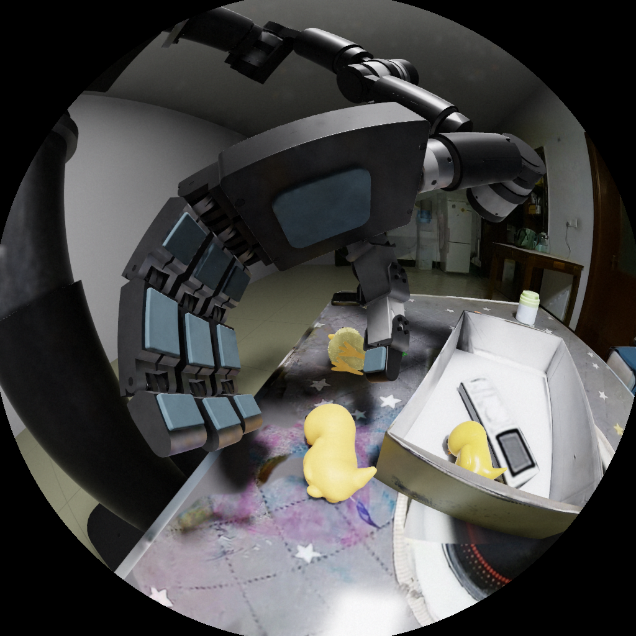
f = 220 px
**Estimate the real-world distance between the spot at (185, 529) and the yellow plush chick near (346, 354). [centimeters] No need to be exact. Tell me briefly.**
Looks like 26 cm.

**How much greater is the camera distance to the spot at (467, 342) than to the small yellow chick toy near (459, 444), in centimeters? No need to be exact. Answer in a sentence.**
My estimate is 17 cm.

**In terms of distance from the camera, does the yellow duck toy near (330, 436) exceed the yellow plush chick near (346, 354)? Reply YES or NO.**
NO.

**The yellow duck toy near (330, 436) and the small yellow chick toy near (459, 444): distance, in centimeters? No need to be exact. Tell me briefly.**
Close to 12 cm.

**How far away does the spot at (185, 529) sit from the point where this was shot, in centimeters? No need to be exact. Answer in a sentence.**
It's about 10 cm away.

